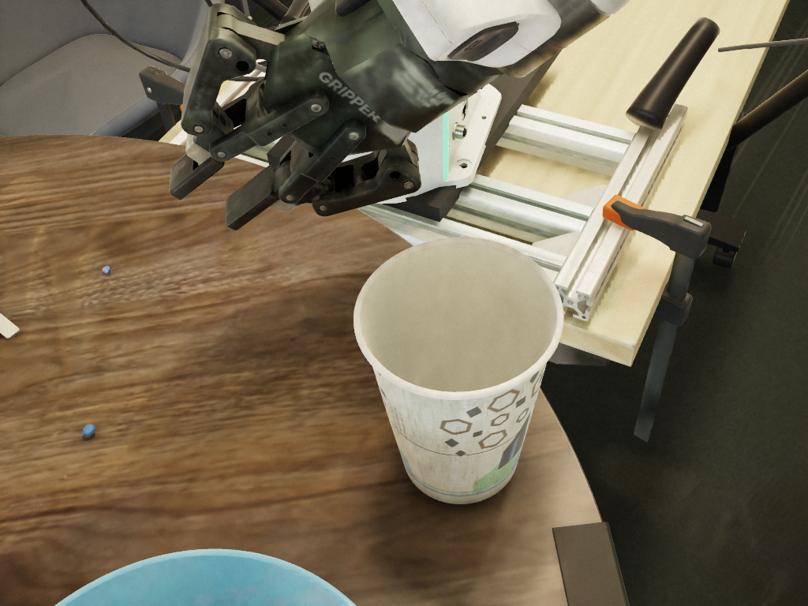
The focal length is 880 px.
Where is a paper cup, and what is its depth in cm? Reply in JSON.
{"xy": [447, 330], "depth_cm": 43.7}
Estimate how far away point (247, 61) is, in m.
0.385
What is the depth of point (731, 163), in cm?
106.4
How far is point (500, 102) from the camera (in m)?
0.962
